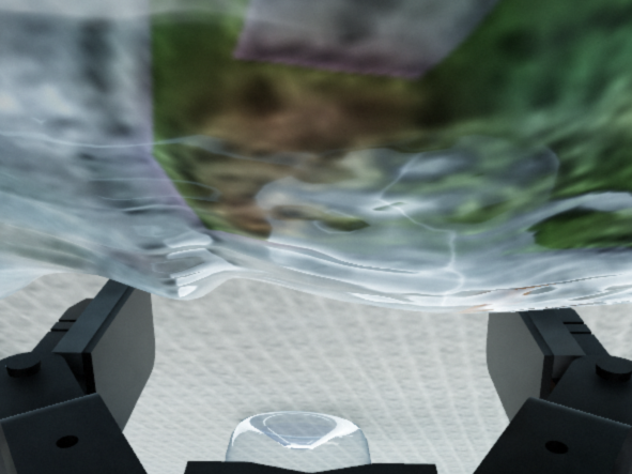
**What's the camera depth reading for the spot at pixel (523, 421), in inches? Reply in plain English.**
About 3 inches.

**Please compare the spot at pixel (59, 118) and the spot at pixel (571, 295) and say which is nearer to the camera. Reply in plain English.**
The spot at pixel (59, 118), it seems.

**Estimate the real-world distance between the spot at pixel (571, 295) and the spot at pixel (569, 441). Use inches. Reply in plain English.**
Best guess: 1 inch.

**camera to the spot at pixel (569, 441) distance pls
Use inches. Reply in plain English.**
Roughly 3 inches.

